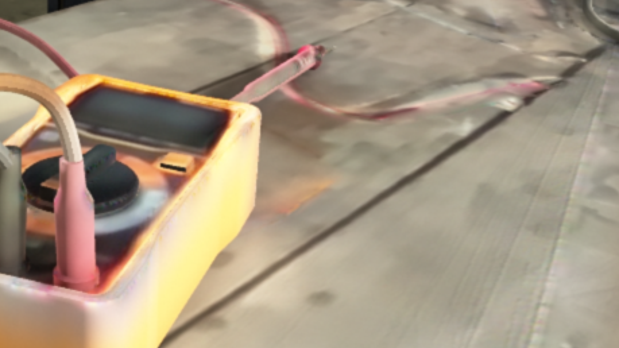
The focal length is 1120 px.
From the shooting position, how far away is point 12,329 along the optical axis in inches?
10.90

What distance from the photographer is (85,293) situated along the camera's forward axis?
10.69 inches

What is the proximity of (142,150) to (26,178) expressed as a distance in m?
0.040

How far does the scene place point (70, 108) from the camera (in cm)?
36.6

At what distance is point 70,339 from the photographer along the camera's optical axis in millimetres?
274

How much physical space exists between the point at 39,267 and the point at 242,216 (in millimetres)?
102

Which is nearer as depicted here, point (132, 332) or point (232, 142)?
point (132, 332)

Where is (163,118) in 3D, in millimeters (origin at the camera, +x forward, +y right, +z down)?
(368, -47, -18)

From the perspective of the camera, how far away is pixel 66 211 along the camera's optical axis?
0.873ft

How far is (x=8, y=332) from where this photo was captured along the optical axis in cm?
27.7

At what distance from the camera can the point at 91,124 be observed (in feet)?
1.175

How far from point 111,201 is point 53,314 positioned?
0.160 ft

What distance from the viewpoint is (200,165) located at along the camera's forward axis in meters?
0.343

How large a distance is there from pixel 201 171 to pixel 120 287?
67 mm

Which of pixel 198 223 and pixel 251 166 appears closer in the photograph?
pixel 198 223

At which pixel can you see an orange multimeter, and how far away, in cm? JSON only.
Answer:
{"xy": [46, 269], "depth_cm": 28.5}

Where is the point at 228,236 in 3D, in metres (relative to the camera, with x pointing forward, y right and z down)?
(0.367, -0.026, 0.020)

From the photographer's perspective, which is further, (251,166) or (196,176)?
(251,166)
